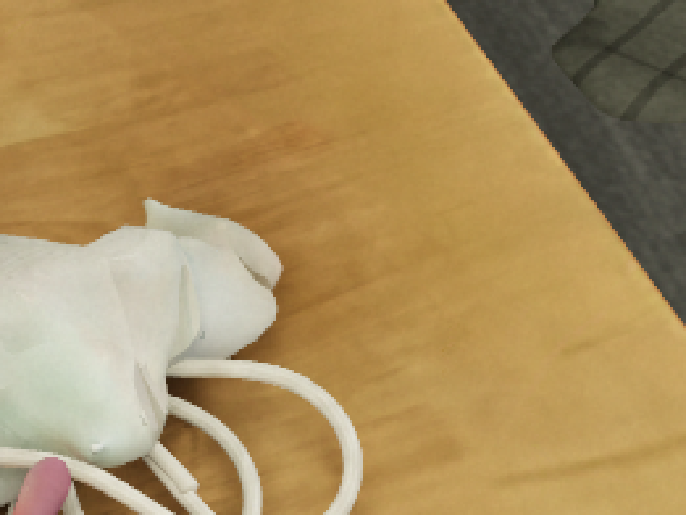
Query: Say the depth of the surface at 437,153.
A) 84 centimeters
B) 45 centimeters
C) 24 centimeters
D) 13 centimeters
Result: A) 84 centimeters
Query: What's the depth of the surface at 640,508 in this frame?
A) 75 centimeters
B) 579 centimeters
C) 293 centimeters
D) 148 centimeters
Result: A) 75 centimeters
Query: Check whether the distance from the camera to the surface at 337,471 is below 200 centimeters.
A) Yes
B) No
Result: A) Yes
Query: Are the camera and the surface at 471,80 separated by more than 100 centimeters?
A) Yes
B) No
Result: B) No
